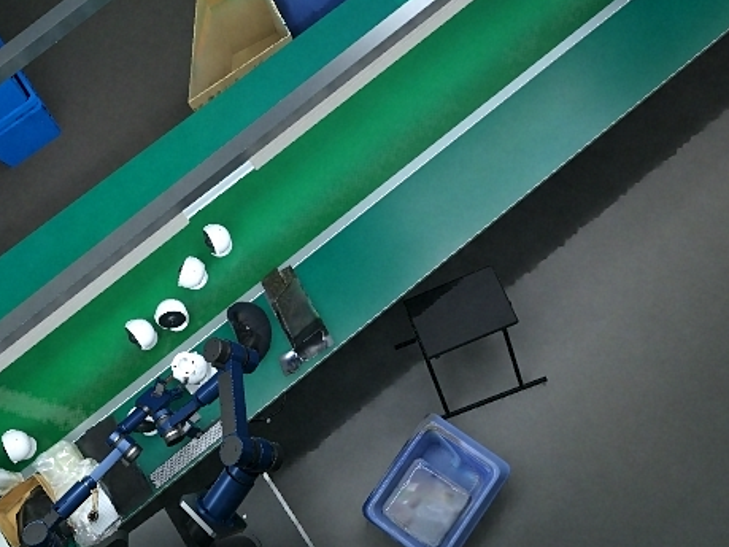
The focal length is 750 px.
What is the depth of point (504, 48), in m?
2.879
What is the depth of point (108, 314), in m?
2.838
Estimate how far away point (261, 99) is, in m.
2.981
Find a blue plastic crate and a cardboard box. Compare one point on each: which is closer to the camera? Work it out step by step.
Blue plastic crate: at (423, 512), depth ≈ 302.5 cm
Cardboard box: at (15, 500), depth ≈ 268.1 cm
Comparison: 268.1 < 302.5
Closer: cardboard box
